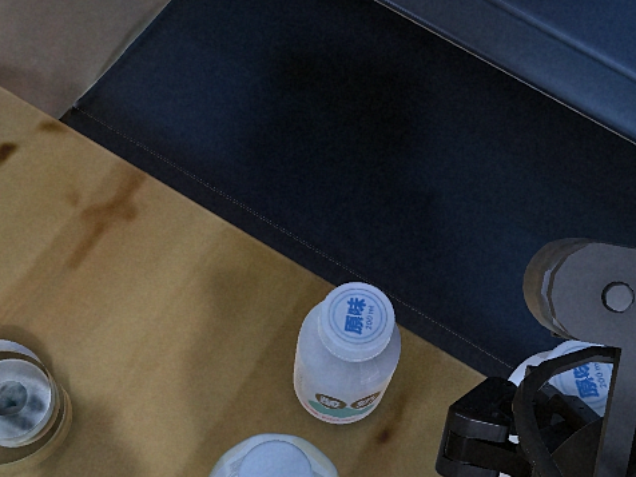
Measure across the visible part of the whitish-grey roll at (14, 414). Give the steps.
Physical size ≈ 5.2 cm
Edges: (14, 359), (14, 447)
Size in the image = 447 - 359 = 88 px
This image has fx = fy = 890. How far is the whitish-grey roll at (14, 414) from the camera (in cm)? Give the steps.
Depth = focal length * physical size / size in the image = 890 * 5.2 / 88 = 52.6 cm
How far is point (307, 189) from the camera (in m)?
0.86
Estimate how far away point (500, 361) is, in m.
0.83
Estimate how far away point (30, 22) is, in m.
0.74
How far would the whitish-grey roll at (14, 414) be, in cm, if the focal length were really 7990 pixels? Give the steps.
Depth = focal length * physical size / size in the image = 7990 * 5.2 / 88 = 472.1 cm
